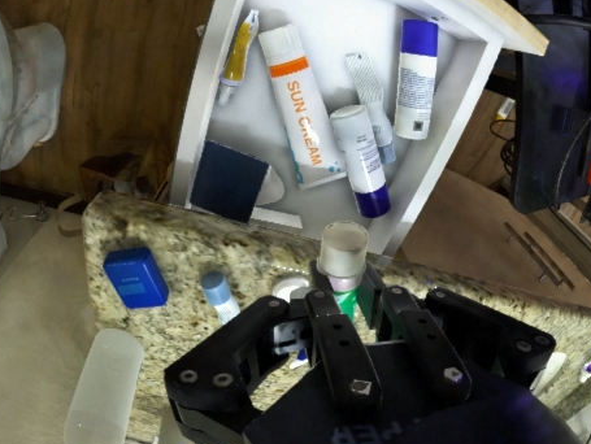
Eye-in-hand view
1. Now determine: the sun cream container at pixel (309, 166) or the translucent bottle at pixel (99, 384), which is farther from the camera? Answer in a sentence.
Of the sun cream container at pixel (309, 166) and the translucent bottle at pixel (99, 384), the camera is farther from the sun cream container.
2. How far into the scene is the white cylindrical container at pixel (411, 127), counting from the camera, in centimetres? Answer in a sentence.
The distance from the camera to the white cylindrical container at pixel (411, 127) is 29.1 cm.
3. What's the distance to the point at (72, 186) from the camera position, in centimetres? Answer in a sentence.
In camera coordinates, the point at (72, 186) has a depth of 103.6 cm.
4. From the camera, how far is the point at (246, 66), in centimetres? Answer in a sentence.
Measured from the camera, the point at (246, 66) is 28.1 cm away.
